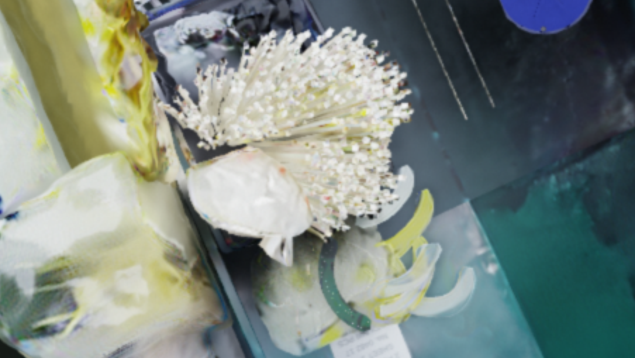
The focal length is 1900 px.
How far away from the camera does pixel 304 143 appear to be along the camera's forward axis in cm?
144.5

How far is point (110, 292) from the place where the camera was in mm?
1379

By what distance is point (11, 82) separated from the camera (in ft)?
4.557

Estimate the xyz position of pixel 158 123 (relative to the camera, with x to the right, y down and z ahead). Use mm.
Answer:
(-119, -42, 1420)

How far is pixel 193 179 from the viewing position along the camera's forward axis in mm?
1381

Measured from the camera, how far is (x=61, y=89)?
1430 millimetres

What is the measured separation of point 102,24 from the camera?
53.67 inches

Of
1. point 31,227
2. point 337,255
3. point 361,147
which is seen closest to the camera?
point 31,227

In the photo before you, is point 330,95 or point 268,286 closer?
point 330,95

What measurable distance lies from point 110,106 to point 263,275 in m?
0.243

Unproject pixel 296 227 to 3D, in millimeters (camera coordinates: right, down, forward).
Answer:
(-16, 36, 1404)

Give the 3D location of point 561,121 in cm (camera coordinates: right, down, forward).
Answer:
(20.5, -4.8, 160.0)

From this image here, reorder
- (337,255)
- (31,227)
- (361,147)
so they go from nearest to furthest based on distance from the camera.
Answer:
1. (31,227)
2. (361,147)
3. (337,255)

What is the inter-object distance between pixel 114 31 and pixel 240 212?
0.524ft

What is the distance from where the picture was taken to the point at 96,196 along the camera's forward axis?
1.384 m

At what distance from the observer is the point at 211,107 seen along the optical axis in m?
1.521

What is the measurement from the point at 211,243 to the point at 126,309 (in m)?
0.113

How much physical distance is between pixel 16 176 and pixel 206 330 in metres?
0.202

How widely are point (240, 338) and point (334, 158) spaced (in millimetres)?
166

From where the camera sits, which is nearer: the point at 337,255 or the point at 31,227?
the point at 31,227

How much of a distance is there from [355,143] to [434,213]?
0.518 ft

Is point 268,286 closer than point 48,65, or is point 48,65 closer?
point 48,65

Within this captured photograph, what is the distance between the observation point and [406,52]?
1586 mm
